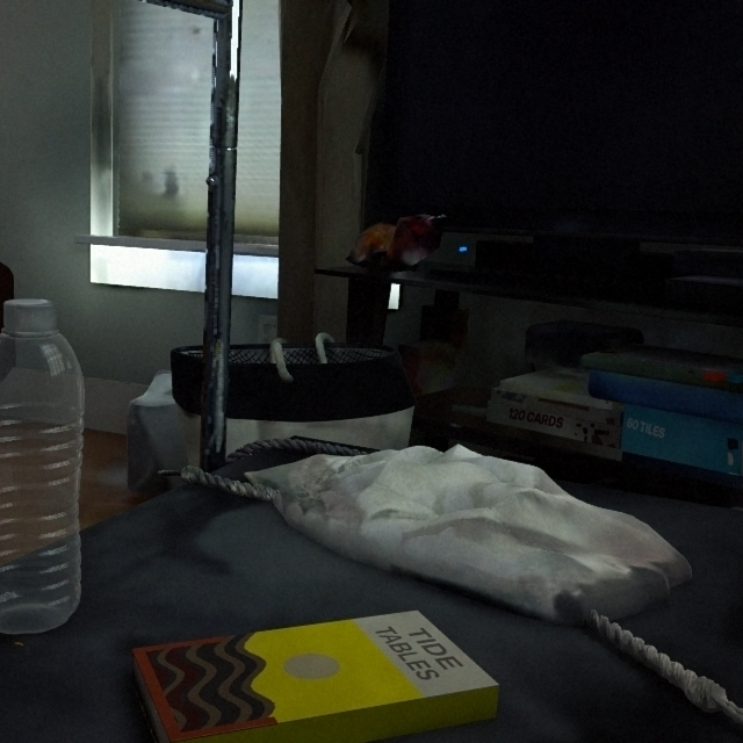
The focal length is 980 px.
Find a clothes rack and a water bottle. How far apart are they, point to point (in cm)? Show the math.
Clothes rack: at (229, 70), depth ≈ 85.5 cm
Water bottle: at (33, 534), depth ≈ 56.5 cm
Offset in the image plane ≈ 36.6 cm
Depth offset = 85.5 - 56.5 = 29.0 cm
Straight-line distance = sqrt(offset in the image plane^2 + depth offset^2) = sqrt(36.6^2 + 29.0^2) = 46.7 cm
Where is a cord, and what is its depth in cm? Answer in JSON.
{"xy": [712, 699], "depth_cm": 52.0}
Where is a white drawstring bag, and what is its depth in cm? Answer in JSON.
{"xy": [489, 549], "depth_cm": 66.3}
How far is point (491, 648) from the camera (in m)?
0.59
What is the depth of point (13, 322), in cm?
55.4
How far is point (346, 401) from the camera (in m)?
1.67
